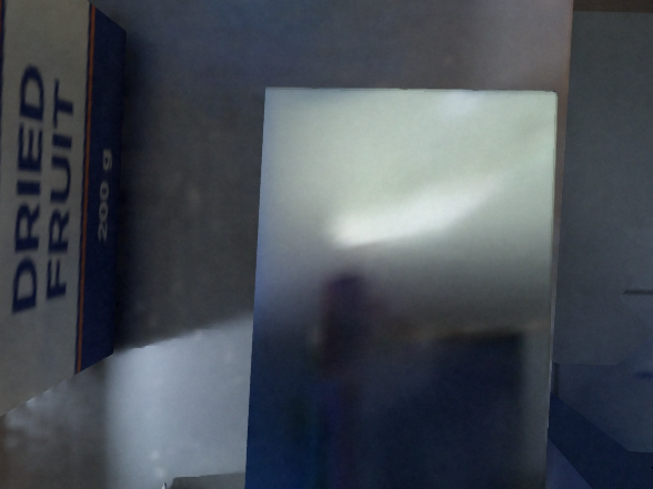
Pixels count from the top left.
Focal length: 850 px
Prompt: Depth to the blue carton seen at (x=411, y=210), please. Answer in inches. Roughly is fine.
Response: 5 inches.

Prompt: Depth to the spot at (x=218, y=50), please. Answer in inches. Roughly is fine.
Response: 11 inches.

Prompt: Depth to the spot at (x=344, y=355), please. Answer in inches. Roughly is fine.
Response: 5 inches.

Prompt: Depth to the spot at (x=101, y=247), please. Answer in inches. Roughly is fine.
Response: 11 inches.

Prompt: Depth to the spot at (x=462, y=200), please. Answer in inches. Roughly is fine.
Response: 5 inches.

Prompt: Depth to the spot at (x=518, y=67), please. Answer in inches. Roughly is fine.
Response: 11 inches.

